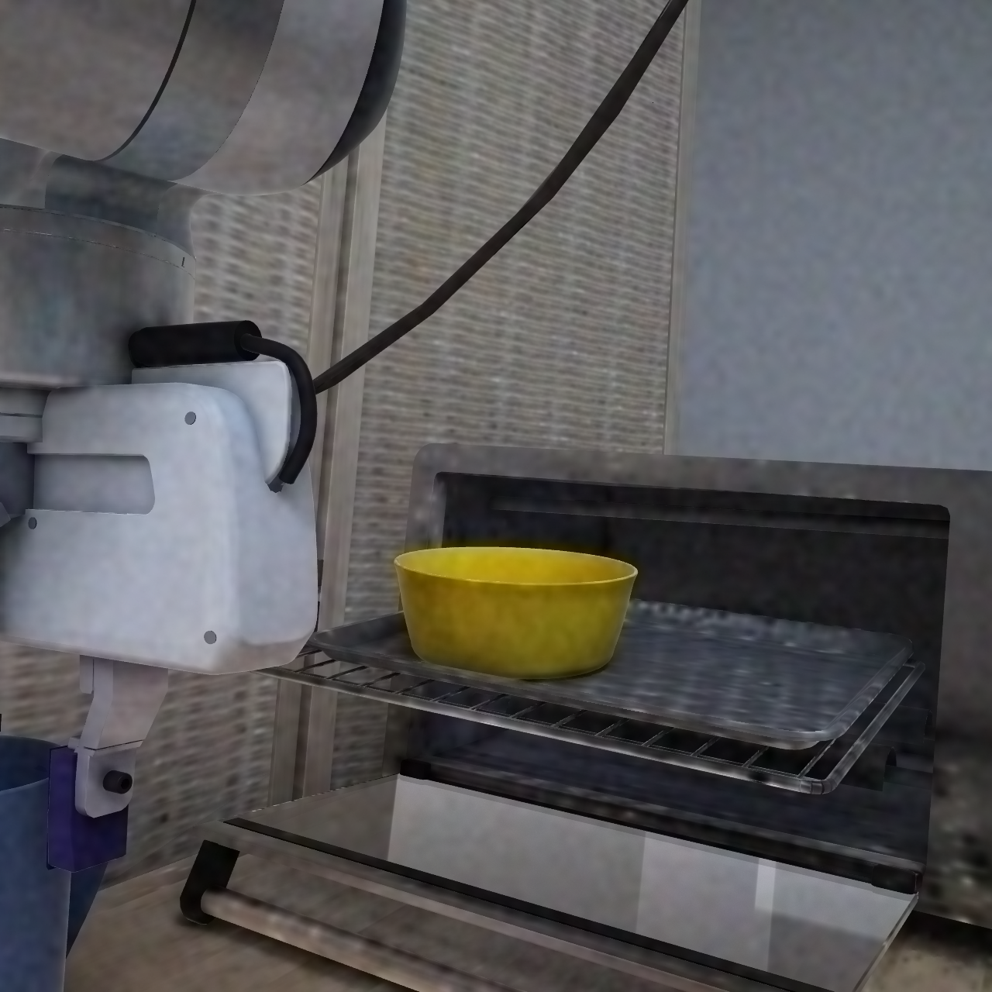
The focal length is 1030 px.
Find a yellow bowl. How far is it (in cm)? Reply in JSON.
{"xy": [464, 597], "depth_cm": 45.8}
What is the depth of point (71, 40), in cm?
20.7
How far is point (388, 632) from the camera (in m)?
0.547
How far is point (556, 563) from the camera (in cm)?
56.1
